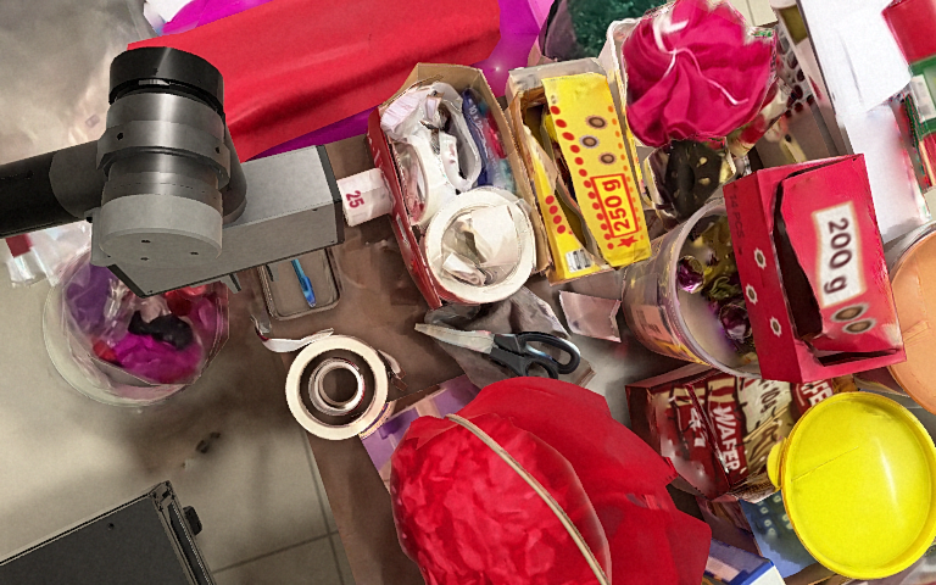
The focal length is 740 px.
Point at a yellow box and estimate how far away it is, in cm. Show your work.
Location: (553, 161)
Edges: (550, 78), (599, 272)
Span in pixels = √((599 − 550)² + (272 − 78)²) = 200 px
Physical span ≈ 19.0 cm
Distance from the camera = focal length × physical span ÷ span in pixels = 740 × 19.0 ÷ 200 = 70.3 cm
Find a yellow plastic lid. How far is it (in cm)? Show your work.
Location: (872, 508)
Edges: (820, 401), (905, 568)
Span in pixels = √((905 − 820)² + (568 − 401)²) = 187 px
Physical span ≈ 18.0 cm
Distance from the camera = focal length × physical span ÷ span in pixels = 740 × 18.0 ÷ 187 = 71.2 cm
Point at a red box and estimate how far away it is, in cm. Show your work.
Location: (797, 296)
Edges: (790, 164), (835, 376)
Span in pixels = √((835 − 790)² + (376 − 164)²) = 217 px
Physical span ≈ 18.4 cm
Distance from the camera = focal length × physical span ÷ span in pixels = 740 × 18.4 ÷ 217 = 62.7 cm
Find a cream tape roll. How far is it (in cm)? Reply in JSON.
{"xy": [349, 430], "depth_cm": 74.0}
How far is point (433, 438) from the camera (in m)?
0.684
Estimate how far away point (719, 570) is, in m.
0.664
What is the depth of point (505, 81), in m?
1.037
